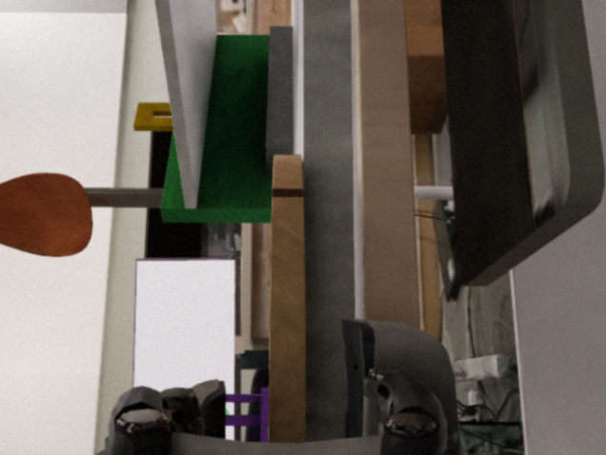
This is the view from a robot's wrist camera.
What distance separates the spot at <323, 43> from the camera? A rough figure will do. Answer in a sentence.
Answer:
Along the camera's viewing axis, the spot at <323, 43> is 26cm out.
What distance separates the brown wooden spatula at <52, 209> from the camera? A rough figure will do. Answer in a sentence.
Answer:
Along the camera's viewing axis, the brown wooden spatula at <52, 209> is 63cm out.
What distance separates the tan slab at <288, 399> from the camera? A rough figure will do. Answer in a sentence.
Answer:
Along the camera's viewing axis, the tan slab at <288, 399> is 19cm out.
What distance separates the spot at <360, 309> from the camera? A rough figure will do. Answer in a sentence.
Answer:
Along the camera's viewing axis, the spot at <360, 309> is 23cm out.
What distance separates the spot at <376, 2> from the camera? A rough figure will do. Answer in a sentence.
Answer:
Along the camera's viewing axis, the spot at <376, 2> is 25cm out.
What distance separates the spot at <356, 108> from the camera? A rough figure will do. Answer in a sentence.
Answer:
Along the camera's viewing axis, the spot at <356, 108> is 25cm out.
